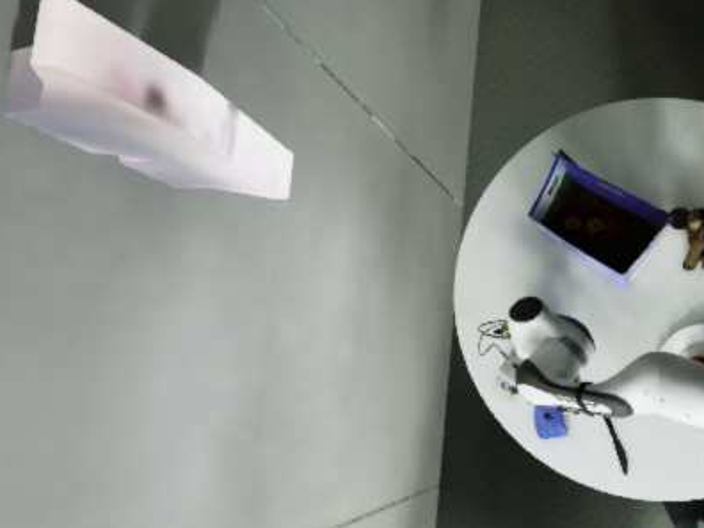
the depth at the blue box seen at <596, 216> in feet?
I'd say 7 ft.
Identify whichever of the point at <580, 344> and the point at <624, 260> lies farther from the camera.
The point at <624, 260> is further away.
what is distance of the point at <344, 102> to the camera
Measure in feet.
The point at <344, 102> sits about 7 ft away.
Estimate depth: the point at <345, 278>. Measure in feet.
About 7 ft.
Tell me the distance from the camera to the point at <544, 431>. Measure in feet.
The camera is 7 ft from the point at <544, 431>.
